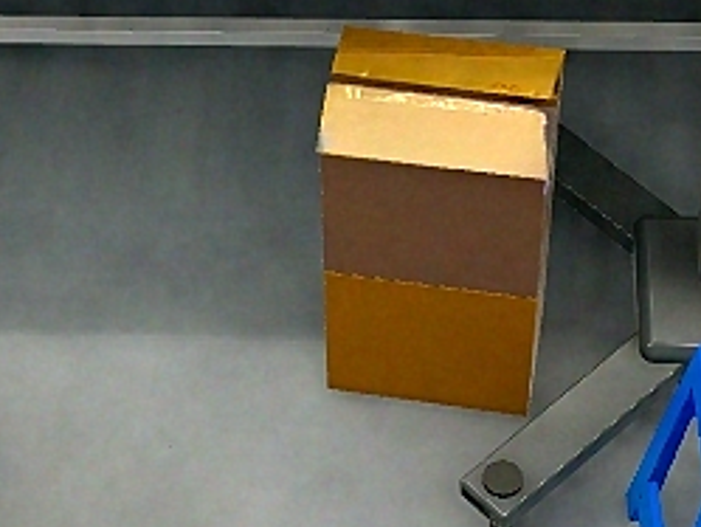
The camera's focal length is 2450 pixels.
Is the spot at (105, 102) further back in the scene than the cardboard box at (451, 119)?
1: Yes 2: No
Answer: 1
Would the spot at (342, 114) be more than 2 m from the camera in this shot?
1: Yes 2: No
Answer: 1
What's the camera depth reading for the spot at (679, 173)?
1: 3.97 m 2: 5.58 m
Answer: 1
please estimate depth for the spot at (173, 193)
1: 3.95 m 2: 6.30 m
Answer: 1
Estimate the true distance between the cardboard box at (451, 119) and the spot at (488, 460).
1: 0.53 m 2: 0.21 m 3: 0.83 m 4: 0.34 m
Answer: 1
how far between the carton at (485, 359) and the spot at (105, 102)
1: 1.52 m 2: 0.87 m
Answer: 2
